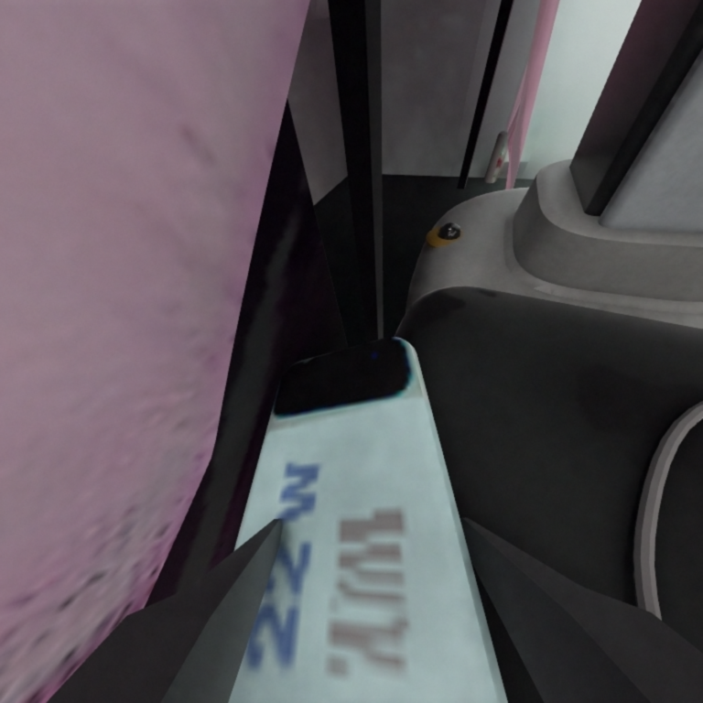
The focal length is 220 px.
How far does the arm still need to advance before the fingertips are even with point (x=278, y=488)? -> 0.006 m
my fingertips and point (x=511, y=254): how far apart? -> 0.413 m
Hey, is point (x=640, y=337) within 0.057 m of your fingertips right now? -> no
How much higher or lower than the tool line is point (x=278, y=488), as seen by the wrist camera? -> up by 0.007 m
Does point (x=278, y=488) appear on the left or right relative to the tool tip? -> left
